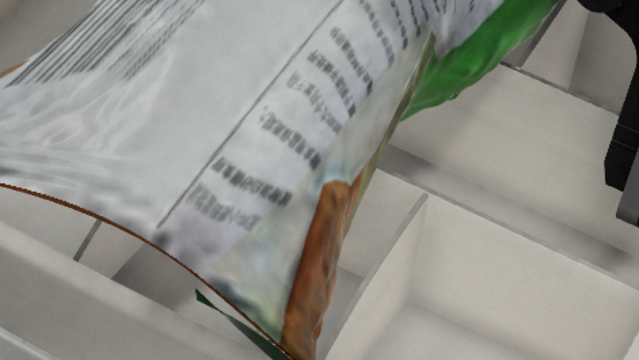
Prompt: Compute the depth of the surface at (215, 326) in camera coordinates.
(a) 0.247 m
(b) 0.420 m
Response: (b)

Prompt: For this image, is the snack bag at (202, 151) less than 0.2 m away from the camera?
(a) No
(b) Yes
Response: (a)

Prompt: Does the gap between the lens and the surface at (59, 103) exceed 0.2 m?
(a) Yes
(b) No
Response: (a)

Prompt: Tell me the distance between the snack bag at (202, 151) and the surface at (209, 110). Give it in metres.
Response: 0.009 m

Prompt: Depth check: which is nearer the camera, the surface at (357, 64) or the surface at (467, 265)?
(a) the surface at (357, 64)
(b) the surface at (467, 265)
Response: (a)

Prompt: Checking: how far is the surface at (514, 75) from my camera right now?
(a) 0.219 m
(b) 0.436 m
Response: (b)

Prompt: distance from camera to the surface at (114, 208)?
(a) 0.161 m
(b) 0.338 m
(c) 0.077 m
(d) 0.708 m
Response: (b)

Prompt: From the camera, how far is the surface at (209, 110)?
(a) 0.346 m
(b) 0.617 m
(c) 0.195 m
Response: (a)

